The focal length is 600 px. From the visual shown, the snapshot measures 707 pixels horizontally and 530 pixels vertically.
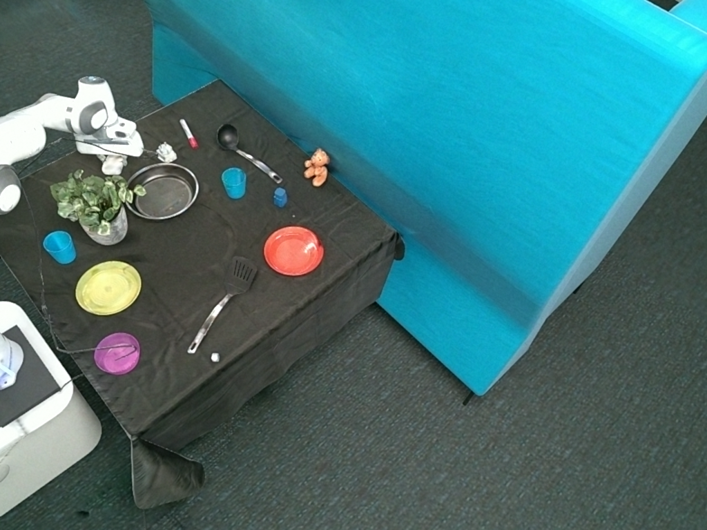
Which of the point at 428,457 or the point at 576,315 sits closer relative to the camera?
the point at 428,457

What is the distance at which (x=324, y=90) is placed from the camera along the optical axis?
1716 mm

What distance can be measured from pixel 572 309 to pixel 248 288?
1.43 meters

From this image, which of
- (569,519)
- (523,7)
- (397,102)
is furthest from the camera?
(569,519)

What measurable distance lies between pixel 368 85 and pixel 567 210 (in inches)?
24.02

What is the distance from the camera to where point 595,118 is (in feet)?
3.63

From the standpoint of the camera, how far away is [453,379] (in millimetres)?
2294

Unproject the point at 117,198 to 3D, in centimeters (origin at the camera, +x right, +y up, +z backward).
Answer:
(-69.0, 19.4, -173.8)

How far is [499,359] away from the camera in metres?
1.92

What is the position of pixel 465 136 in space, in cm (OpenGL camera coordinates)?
(26.1, 29.9, -139.3)

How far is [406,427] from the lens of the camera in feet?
7.15

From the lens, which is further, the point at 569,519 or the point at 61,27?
the point at 61,27

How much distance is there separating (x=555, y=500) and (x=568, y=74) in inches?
61.17

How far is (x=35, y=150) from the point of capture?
4.949ft

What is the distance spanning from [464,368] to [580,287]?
0.83m

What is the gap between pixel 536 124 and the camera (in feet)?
3.99

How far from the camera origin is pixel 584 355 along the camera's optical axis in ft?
7.83
